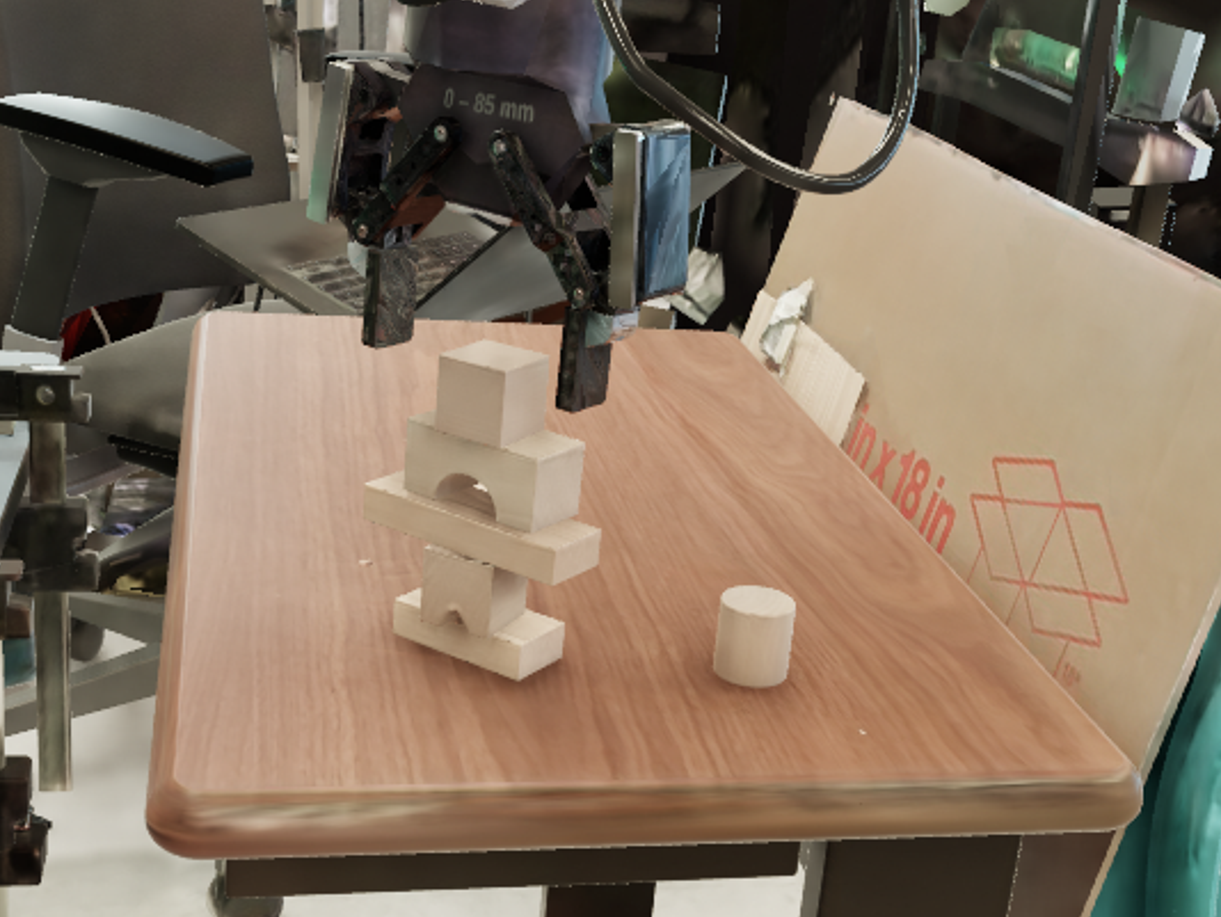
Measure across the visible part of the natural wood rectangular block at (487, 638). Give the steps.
Physical size: about 6.6 cm
Edge pixels: (393, 619), (562, 653)
Size in pixels = sqrt((562 - 393)^2 + (653 - 619)^2) = 172 px
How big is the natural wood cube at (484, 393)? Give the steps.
Physical size: about 4.0 cm
Edge pixels: (437, 390), (546, 398)
Size in pixels = sqrt((546 - 437)^2 + (398 - 390)^2) = 109 px
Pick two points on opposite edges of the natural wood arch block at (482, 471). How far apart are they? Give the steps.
Physical size: about 6.8 cm
Edge pixels: (404, 457), (580, 489)
Size in pixels = sqrt((580 - 404)^2 + (489 - 457)^2) = 179 px
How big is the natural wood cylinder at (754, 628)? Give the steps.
Physical size: about 3.8 cm
Edge pixels: (747, 685), (760, 588)
Size in pixels = sqrt((760 - 747)^2 + (685 - 588)^2) = 98 px
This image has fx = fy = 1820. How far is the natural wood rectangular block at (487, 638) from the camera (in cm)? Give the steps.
Distance = focal length * physical size / size in pixels = 1820 * 6.6 / 172 = 69.8 cm
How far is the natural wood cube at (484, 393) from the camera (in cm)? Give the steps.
Distance = focal length * physical size / size in pixels = 1820 * 4.0 / 109 = 66.8 cm
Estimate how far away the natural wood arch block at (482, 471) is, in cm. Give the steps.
Distance = focal length * physical size / size in pixels = 1820 * 6.8 / 179 = 69.1 cm
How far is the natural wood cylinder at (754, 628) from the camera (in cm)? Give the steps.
Distance = focal length * physical size / size in pixels = 1820 * 3.8 / 98 = 70.6 cm
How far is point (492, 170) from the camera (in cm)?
62.8
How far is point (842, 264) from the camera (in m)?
1.12
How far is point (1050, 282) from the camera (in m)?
0.86
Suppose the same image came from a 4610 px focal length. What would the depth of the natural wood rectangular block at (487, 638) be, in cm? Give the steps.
Distance = focal length * physical size / size in pixels = 4610 * 6.6 / 172 = 176.9 cm
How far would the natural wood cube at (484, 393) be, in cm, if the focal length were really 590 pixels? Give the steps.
Distance = focal length * physical size / size in pixels = 590 * 4.0 / 109 = 21.7 cm
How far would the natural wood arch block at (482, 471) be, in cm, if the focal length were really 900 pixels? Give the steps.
Distance = focal length * physical size / size in pixels = 900 * 6.8 / 179 = 34.2 cm
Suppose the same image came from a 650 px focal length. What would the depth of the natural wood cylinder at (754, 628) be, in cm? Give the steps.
Distance = focal length * physical size / size in pixels = 650 * 3.8 / 98 = 25.2 cm
